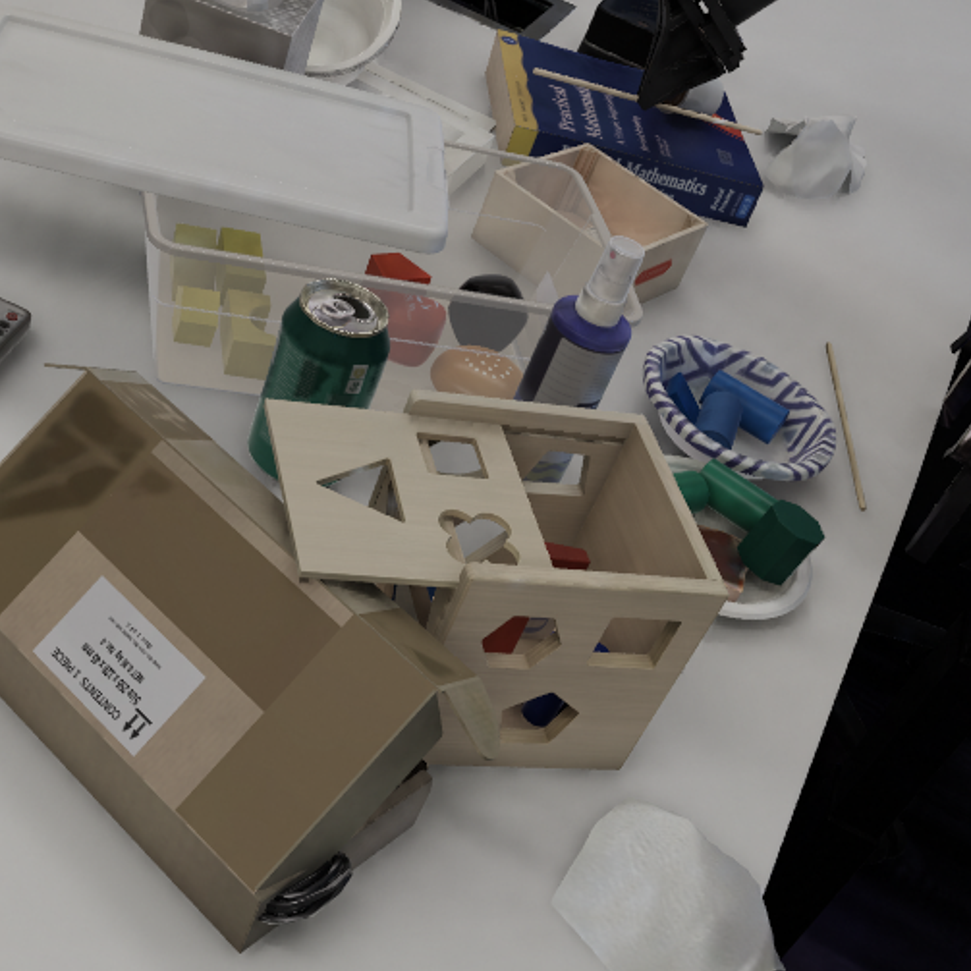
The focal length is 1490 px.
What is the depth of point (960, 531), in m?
1.603
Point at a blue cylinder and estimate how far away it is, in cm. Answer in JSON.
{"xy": [761, 425], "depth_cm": 109.5}
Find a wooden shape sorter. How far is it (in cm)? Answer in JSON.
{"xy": [657, 603], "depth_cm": 73.2}
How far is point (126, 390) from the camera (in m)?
0.754
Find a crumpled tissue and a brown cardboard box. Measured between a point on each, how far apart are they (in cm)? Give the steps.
Crumpled tissue: at (686, 921), depth: about 75.4 cm
Brown cardboard box: at (284, 719), depth: about 67.3 cm
Difference in the image plane: about 22.7 cm
Depth difference = 75.4 - 67.3 = 8.1 cm
Total distance = sqrt(difference in the image plane^2 + depth difference^2) = sqrt(22.7^2 + 8.1^2) = 24.1 cm
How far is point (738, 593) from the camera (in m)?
0.946
